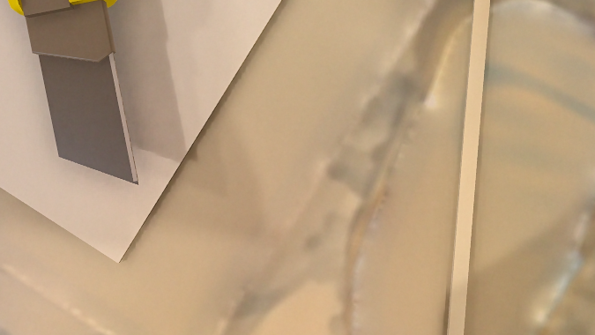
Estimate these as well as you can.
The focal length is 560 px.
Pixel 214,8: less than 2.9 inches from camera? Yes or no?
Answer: No
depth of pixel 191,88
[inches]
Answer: 5.6 inches
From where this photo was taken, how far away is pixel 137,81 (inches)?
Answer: 5.6 inches
